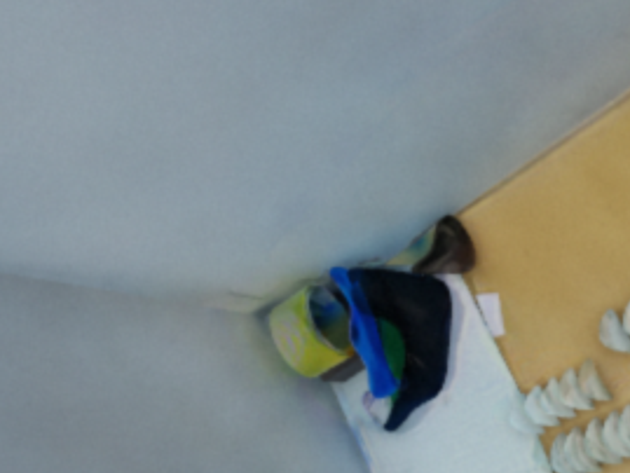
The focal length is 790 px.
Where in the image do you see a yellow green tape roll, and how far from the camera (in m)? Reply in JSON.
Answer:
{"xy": [303, 331], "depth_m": 0.774}

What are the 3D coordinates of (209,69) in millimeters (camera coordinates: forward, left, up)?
(519, 68, 106)

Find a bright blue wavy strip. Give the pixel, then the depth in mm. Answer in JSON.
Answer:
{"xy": [378, 371], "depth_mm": 775}

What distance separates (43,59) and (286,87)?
170mm

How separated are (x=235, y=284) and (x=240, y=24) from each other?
0.337m

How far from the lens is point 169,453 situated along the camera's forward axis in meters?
0.631

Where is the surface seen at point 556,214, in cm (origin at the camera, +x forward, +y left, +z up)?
(78.2, -23.8, 2.1)

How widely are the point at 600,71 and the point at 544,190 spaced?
0.428 ft

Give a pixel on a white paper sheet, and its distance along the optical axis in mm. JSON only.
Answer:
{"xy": [462, 443], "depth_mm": 786}

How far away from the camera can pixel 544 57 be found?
661 mm

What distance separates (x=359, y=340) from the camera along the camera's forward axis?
30.94 inches

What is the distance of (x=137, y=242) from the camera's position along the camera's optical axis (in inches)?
25.64

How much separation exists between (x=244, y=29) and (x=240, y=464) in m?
0.379

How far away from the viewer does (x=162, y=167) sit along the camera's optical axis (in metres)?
0.583

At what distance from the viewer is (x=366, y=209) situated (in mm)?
759

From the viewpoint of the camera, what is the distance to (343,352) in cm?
79.0

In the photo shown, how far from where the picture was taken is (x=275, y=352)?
0.844 metres
